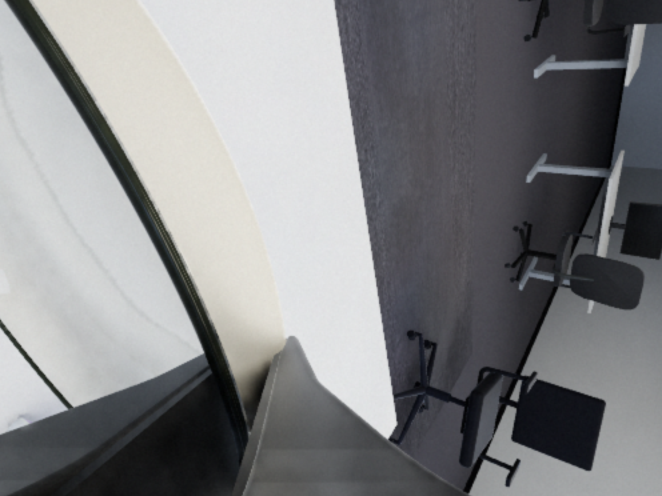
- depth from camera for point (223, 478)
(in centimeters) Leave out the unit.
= 7.4
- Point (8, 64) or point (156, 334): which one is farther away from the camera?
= point (156, 334)
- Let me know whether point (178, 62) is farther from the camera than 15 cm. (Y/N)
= N
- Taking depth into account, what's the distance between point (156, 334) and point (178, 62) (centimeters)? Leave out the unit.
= 10.1
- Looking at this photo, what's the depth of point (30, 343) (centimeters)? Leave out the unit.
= 18.7
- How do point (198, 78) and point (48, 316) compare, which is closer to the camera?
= point (48, 316)
